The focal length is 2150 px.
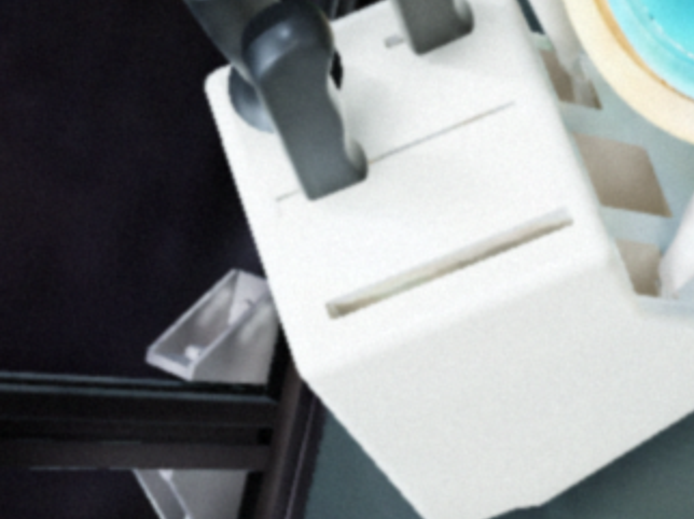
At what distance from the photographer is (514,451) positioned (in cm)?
49.2

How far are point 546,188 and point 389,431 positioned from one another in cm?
7.1

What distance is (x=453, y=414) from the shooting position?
18.04 inches

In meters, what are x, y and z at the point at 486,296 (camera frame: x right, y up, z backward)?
(0.027, -0.007, -0.411)

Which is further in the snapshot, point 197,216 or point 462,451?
point 197,216

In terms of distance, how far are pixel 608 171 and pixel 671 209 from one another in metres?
0.019

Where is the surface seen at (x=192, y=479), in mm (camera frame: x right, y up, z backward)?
(-42, -59, -579)

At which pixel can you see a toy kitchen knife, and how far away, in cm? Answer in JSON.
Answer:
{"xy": [302, 61], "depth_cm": 37.9}

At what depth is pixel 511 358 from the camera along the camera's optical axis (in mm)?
439

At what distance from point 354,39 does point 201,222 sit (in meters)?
0.161

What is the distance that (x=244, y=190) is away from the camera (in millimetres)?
431

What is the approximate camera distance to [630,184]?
49.5cm

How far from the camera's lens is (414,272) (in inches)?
16.48

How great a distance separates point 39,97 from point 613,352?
6.70 inches

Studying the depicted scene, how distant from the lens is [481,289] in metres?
0.411

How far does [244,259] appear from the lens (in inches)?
23.92
